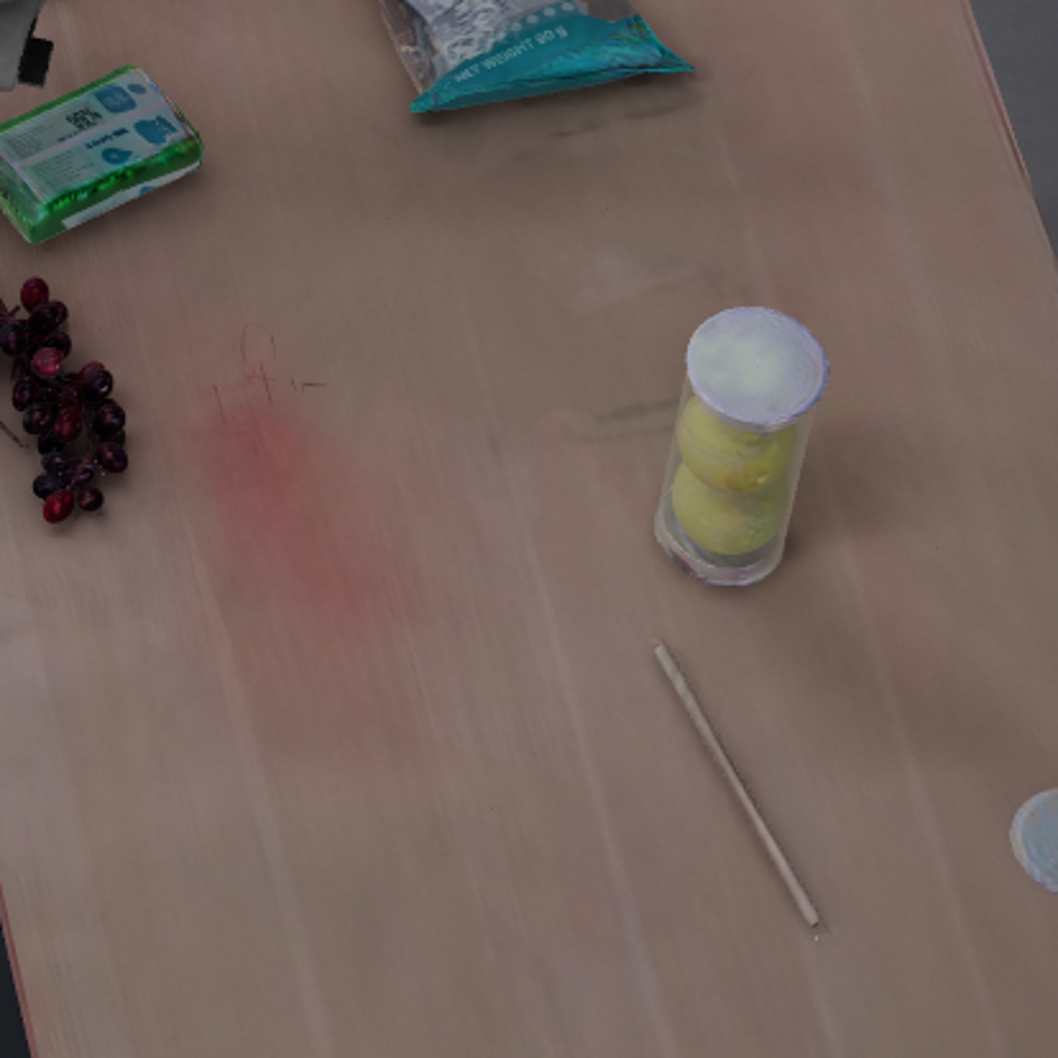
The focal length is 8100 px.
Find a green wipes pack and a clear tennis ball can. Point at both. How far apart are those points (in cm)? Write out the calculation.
Green wipes pack: pixel (72, 167), depth ~ 458.6 cm
Clear tennis ball can: pixel (716, 481), depth ~ 444.5 cm
Gap in the image plane ~ 40.1 cm
Depth gap = 458.6 - 444.5 = 14.1 cm
Total distance = sqrt(gap in the image plane**2 + depth gap**2) = sqrt(40.1**2 + 14.1**2) = 42.5 cm
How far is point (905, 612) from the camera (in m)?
4.532
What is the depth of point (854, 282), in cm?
468.3
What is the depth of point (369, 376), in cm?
457.5
